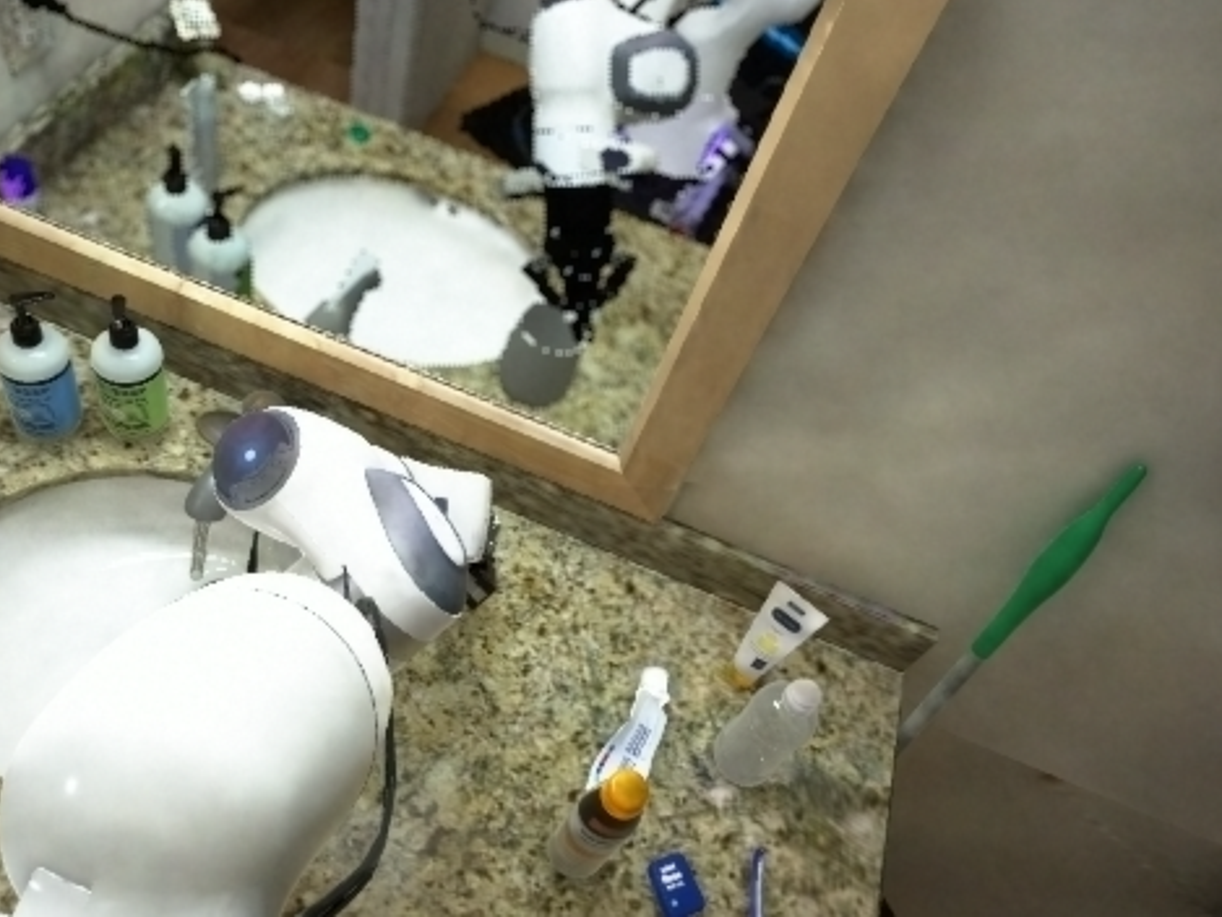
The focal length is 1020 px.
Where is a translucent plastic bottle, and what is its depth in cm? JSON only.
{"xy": [780, 738], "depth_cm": 89.7}
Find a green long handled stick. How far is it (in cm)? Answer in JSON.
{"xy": [1053, 577], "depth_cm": 88.6}
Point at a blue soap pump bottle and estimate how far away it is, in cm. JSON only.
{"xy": [32, 410], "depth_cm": 101.4}
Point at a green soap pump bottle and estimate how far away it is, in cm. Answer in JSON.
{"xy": [128, 412], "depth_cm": 103.9}
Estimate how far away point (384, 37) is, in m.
0.77
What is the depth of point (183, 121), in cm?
89.6
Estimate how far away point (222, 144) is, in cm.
90.1
